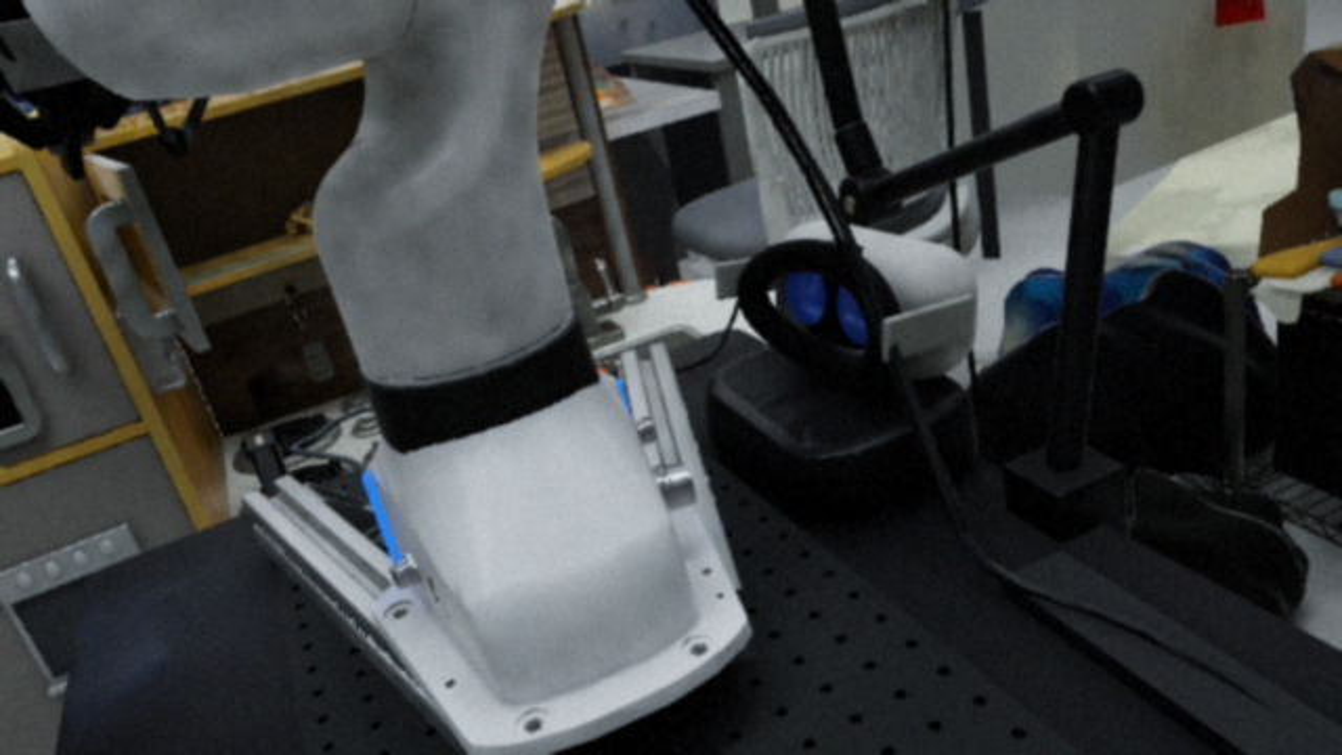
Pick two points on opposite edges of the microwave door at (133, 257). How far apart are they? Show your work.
True span ≈ 5.6 cm
Edges: (103, 271), (165, 244)
Span in the image = √((165 - 103)² + (271 - 244)²) = 68 px
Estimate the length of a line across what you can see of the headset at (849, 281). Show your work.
True span ≈ 10.6 cm
Edges: (828, 379), (861, 228)
Span in the image = √((861 - 828)² + (379 - 228)²) = 155 px
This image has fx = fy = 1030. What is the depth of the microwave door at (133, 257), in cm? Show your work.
Depth = focal length × true span / span in the image = 1030 × 5.6 / 68 = 84.8 cm
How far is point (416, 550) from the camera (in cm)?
49.8
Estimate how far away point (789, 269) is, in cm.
71.4
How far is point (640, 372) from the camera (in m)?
0.787
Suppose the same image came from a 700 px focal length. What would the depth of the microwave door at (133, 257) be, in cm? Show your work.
Depth = focal length × true span / span in the image = 700 × 5.6 / 68 = 57.6 cm
